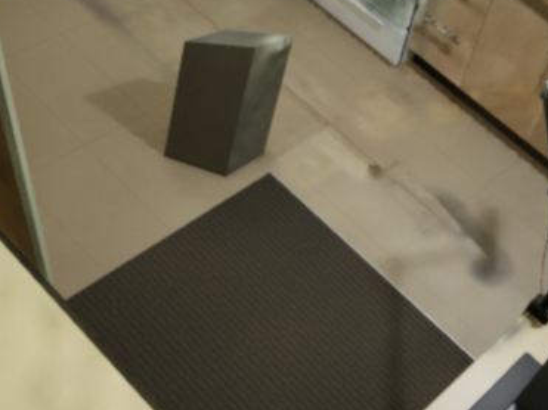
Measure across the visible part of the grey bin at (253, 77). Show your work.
Actual size ~ 40.7 cm
Edge pixels: (176, 85), (274, 110)
Apparent size = sqrt((274 - 176)**2 + (110 - 85)**2) = 101 px
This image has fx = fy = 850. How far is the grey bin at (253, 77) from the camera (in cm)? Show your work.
Distance from the camera = focal length * actual size / apparent size = 850 * 40.7 / 101 = 342.5 cm
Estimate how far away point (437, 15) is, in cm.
382.3
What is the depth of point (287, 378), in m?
3.082
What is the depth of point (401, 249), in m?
3.523
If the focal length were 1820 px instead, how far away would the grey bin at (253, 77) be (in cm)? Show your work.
Distance from the camera = focal length * actual size / apparent size = 1820 * 40.7 / 101 = 733.4 cm
